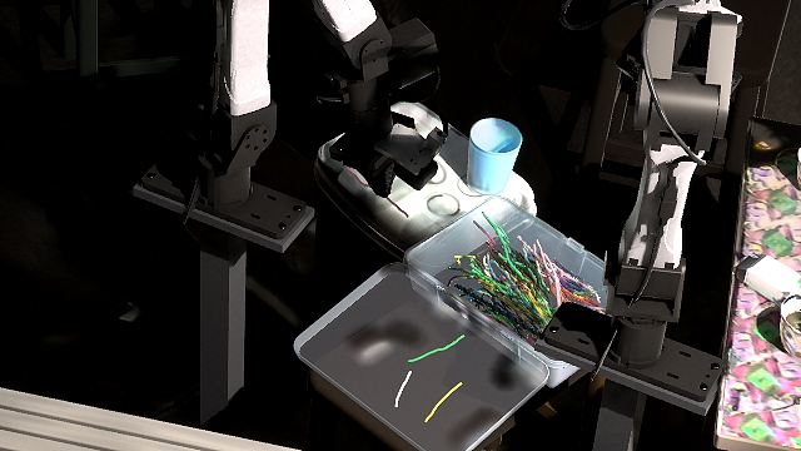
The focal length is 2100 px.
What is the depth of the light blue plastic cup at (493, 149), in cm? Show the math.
True size: about 10.6 cm
Edges: (491, 195), (496, 119)
Size in the image = sqrt((496 - 491)^2 + (195 - 119)^2) = 76 px
Depth = focal length * true size / size in the image = 2100 * 10.6 / 76 = 292.9 cm
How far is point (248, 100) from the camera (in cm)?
245.3
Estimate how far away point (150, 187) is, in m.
2.571
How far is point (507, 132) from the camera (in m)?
2.916
